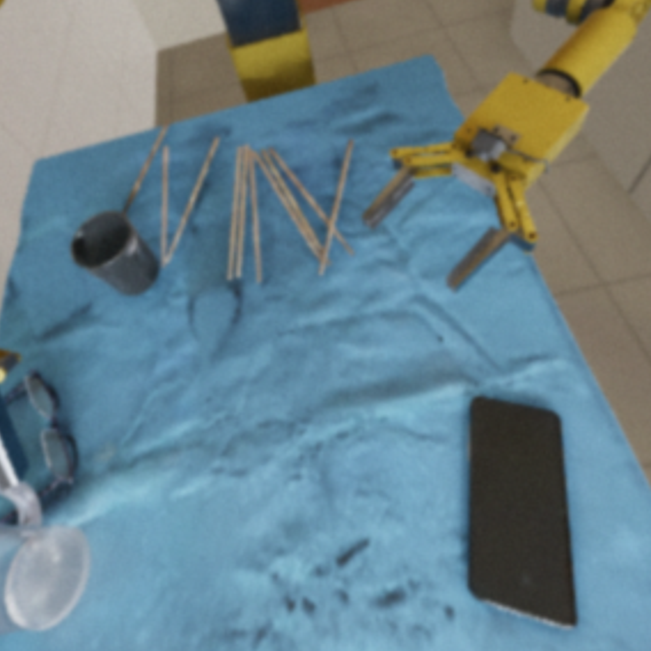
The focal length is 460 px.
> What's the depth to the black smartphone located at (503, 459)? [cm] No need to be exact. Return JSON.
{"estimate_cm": 51}
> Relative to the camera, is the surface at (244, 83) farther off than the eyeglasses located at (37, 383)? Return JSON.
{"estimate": true}
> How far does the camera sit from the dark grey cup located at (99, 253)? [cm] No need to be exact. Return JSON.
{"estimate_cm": 59}
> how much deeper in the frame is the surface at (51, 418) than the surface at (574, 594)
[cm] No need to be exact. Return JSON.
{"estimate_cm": 9}
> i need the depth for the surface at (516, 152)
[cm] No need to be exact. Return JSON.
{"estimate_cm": 43}
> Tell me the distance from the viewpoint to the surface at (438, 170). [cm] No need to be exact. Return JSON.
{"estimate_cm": 48}
